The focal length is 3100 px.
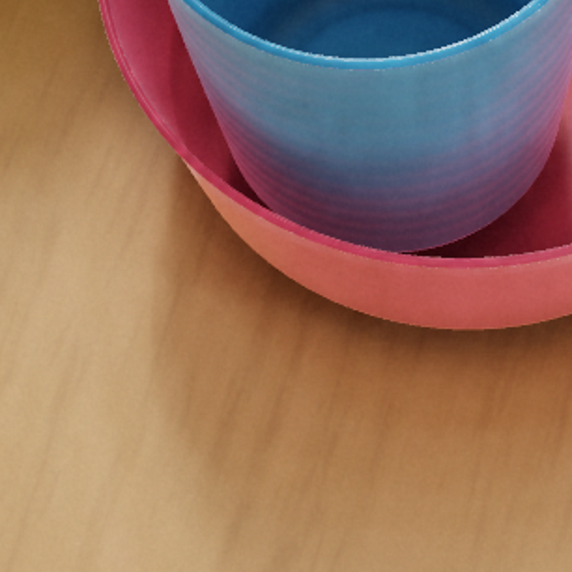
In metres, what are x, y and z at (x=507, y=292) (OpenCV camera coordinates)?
(0.034, 0.001, 0.481)

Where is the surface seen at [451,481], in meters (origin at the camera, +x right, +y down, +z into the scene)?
(0.027, 0.032, 0.501)

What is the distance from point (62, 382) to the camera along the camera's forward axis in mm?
513

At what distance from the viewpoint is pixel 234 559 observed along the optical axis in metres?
0.50

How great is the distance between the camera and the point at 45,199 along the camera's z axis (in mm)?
528

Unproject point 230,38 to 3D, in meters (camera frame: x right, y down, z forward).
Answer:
(-0.008, -0.036, 0.447)

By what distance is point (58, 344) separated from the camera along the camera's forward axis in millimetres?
516

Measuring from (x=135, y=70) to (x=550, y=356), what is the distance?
83mm

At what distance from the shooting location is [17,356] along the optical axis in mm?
516

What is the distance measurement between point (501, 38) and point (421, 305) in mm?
61

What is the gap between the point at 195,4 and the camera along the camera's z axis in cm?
44.5

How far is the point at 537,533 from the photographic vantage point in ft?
1.63

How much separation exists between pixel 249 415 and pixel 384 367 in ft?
0.08

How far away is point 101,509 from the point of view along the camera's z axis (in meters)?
0.50

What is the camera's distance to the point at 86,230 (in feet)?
1.72
